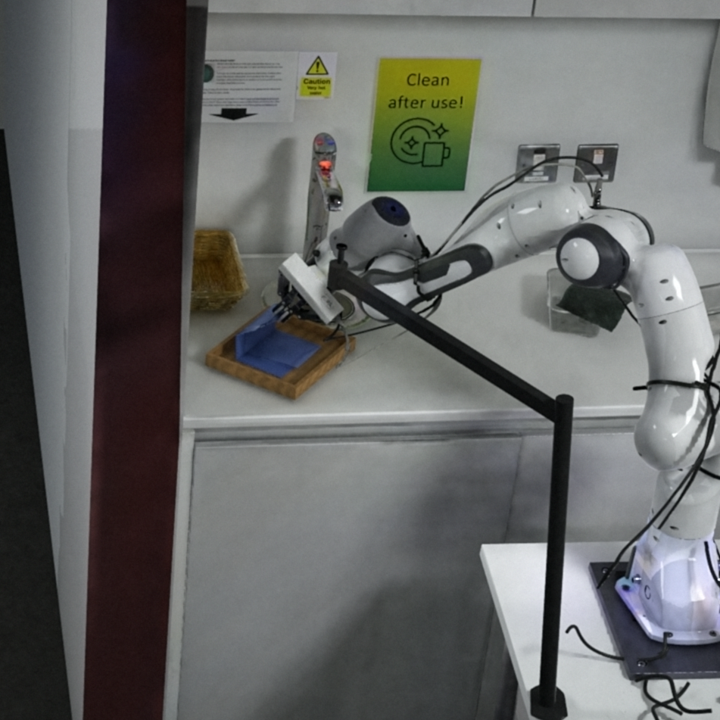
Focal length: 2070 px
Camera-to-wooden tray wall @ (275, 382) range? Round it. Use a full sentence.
The wooden tray wall @ (275, 382) lies at roughly 12 ft from the camera.

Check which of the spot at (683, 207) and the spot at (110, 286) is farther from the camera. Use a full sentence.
Out of the spot at (683, 207) and the spot at (110, 286), the one further from the camera is the spot at (683, 207).

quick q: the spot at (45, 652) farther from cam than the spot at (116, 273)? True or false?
True.

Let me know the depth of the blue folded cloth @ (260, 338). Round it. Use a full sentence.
As far as I can tell, the blue folded cloth @ (260, 338) is 13 ft from the camera.

